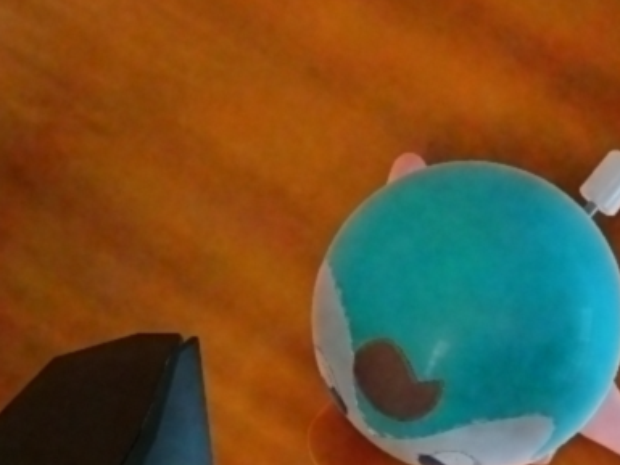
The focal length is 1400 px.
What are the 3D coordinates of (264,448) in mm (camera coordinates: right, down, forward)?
(-6, 31, 201)

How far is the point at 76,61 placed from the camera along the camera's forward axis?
0.208 m

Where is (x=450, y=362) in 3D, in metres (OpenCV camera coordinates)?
(0.013, 0.012, 0.132)

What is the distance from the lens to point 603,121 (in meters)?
0.200

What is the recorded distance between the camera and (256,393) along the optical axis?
0.662 feet

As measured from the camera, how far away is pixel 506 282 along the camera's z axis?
0.132 metres

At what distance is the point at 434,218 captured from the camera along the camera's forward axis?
13.6 centimetres

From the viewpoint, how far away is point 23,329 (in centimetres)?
20.5

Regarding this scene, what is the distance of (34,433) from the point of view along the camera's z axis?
4.54 inches

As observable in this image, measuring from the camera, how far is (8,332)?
20.5 centimetres

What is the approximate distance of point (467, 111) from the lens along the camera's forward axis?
202 millimetres
